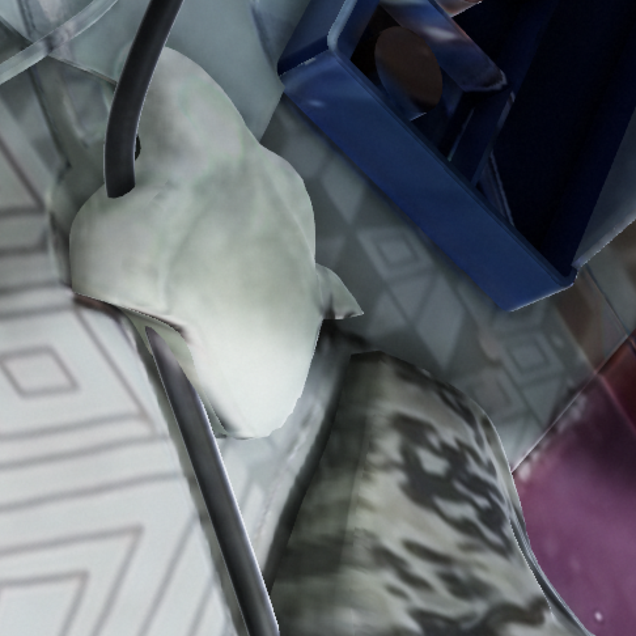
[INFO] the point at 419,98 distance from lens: 56.8 centimetres.
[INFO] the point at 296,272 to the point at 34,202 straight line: 5.3 centimetres.
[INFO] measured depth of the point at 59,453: 50.2 centimetres.
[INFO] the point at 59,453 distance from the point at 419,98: 11.7 centimetres.
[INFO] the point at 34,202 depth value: 51.5 centimetres.
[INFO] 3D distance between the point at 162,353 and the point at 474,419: 7.6 centimetres.
